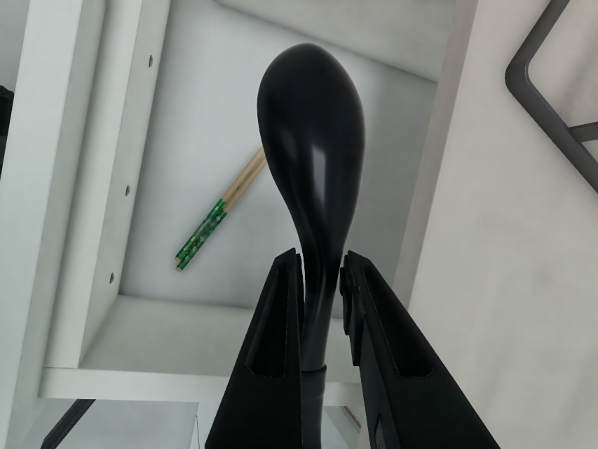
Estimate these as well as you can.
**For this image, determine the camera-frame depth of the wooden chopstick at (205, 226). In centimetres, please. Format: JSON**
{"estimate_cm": 33.7}

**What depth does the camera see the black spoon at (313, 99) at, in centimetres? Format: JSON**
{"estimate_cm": 10.9}

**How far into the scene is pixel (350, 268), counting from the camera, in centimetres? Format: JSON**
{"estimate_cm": 11.4}

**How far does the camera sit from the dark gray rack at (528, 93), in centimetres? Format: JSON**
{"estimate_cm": 18.8}

